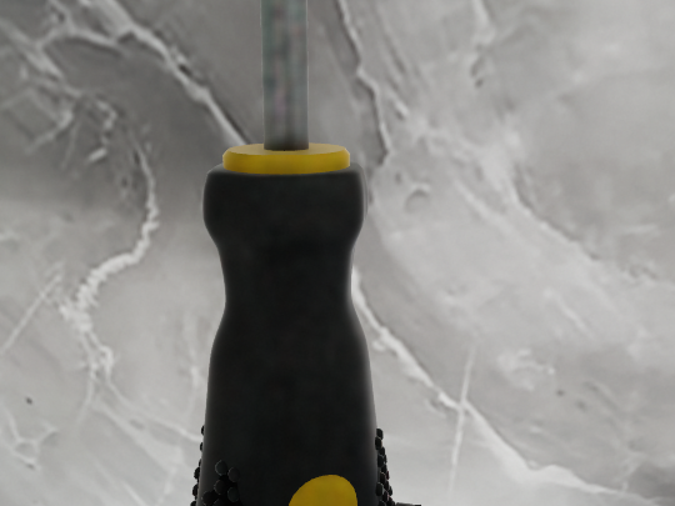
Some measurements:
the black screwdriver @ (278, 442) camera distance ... 69 mm
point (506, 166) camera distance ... 151 mm
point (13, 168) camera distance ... 140 mm
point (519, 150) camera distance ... 150 mm
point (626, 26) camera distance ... 148 mm
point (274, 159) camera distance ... 65 mm
